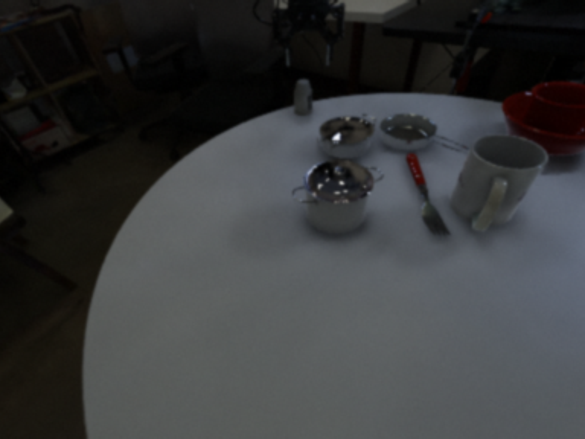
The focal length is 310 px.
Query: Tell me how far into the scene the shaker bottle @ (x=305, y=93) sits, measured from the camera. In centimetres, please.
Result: 69.4
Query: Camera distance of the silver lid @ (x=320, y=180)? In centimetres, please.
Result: 43.3
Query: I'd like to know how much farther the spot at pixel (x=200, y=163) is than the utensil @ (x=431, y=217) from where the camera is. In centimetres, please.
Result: 13.6
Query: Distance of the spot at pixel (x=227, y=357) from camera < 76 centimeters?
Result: Yep
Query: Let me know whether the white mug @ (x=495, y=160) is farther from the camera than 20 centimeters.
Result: Yep
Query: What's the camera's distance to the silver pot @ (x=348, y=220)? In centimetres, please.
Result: 44.5
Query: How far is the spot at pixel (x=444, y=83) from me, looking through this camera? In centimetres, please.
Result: 195.0
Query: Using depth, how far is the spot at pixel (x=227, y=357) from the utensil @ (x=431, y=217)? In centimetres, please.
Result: 34.9
